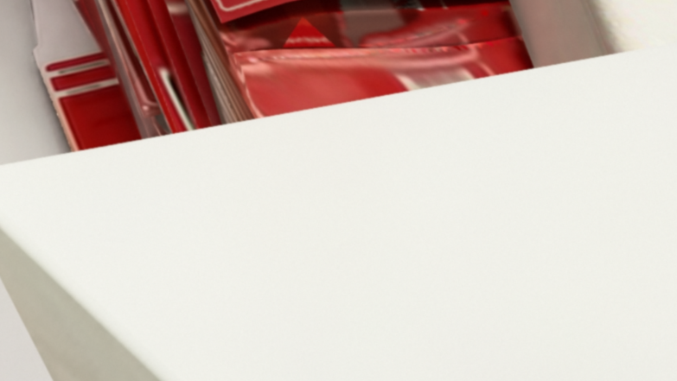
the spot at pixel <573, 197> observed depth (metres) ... 0.347
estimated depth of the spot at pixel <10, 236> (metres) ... 0.341
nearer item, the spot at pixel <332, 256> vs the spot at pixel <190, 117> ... spot at pixel <332, 256>
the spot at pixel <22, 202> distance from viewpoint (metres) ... 0.344
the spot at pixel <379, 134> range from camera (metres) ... 0.356
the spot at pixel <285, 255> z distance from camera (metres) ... 0.338
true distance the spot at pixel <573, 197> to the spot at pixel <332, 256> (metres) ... 0.049
